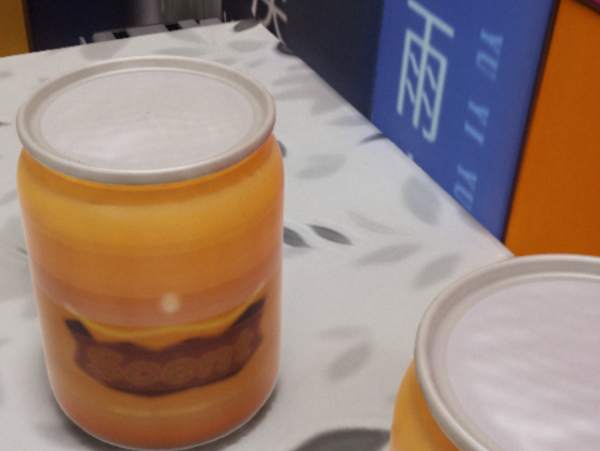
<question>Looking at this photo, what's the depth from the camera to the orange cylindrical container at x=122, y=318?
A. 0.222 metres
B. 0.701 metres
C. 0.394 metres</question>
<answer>A.</answer>
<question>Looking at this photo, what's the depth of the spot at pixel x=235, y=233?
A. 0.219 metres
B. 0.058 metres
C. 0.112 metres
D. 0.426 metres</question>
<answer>A.</answer>
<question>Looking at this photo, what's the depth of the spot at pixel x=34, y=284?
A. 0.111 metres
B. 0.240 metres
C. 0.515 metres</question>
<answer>B.</answer>
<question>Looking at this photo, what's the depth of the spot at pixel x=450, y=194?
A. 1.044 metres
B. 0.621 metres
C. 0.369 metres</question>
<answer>C.</answer>
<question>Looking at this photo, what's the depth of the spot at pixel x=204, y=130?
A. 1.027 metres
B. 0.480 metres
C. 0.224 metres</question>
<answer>C.</answer>
